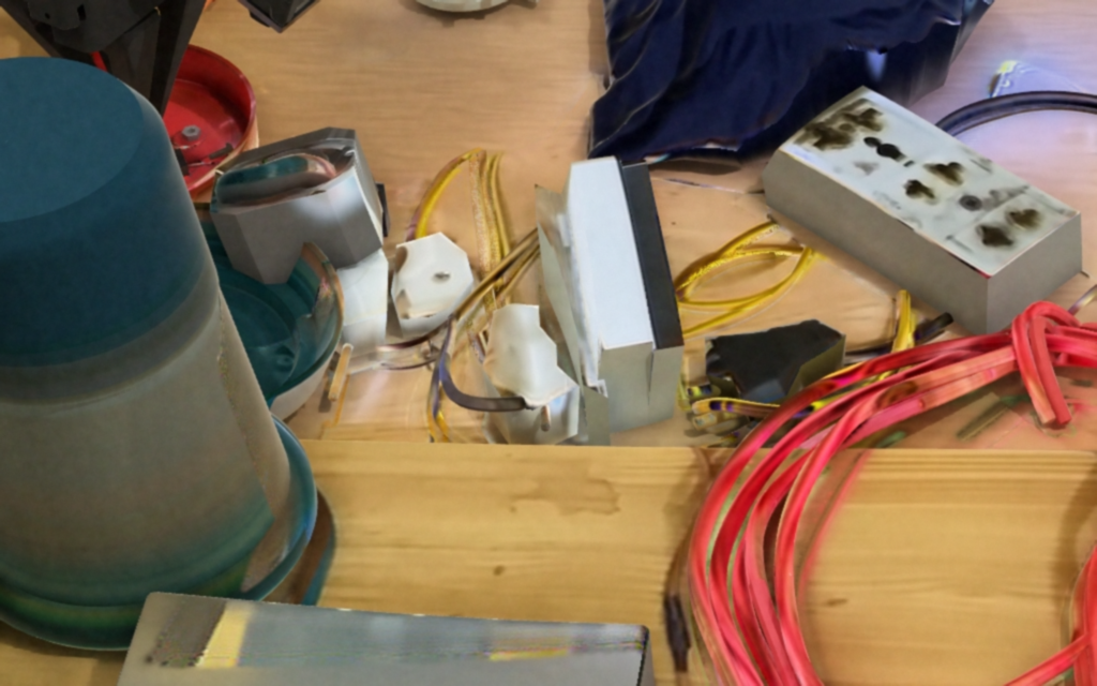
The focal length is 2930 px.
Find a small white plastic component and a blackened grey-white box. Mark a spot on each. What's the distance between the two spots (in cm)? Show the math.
Small white plastic component: at (546, 390), depth ≈ 99.2 cm
Blackened grey-white box: at (885, 213), depth ≈ 103.1 cm
Offset in the image plane ≈ 13.4 cm
Depth offset = 103.1 − 99.2 = 3.9 cm
Straight-line distance = √(offset in the image plane² + depth offset²) = √(13.4² + 3.9²) = 14.0 cm
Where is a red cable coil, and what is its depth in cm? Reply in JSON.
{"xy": [810, 676], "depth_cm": 86.4}
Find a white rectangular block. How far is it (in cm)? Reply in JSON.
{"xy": [624, 288], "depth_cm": 99.6}
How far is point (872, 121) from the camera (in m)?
1.071
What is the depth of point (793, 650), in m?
0.873
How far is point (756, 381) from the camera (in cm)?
99.6
